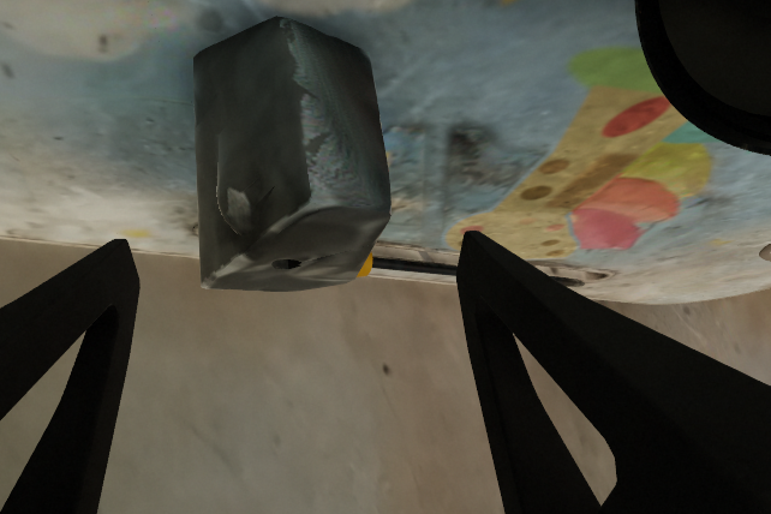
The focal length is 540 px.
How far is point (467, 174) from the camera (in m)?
0.236
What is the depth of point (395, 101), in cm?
18.7
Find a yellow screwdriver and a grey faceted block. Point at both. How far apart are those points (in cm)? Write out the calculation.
Yellow screwdriver: at (406, 264), depth ~ 31.7 cm
Grey faceted block: at (285, 119), depth ~ 13.3 cm
Difference across the image ~ 7.9 cm
Depth difference = 31.7 - 13.3 = 18.4 cm
Straight-line distance = sqrt(difference across the image**2 + depth difference**2) = sqrt(7.9**2 + 18.4**2) = 20.0 cm
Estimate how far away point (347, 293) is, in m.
0.357
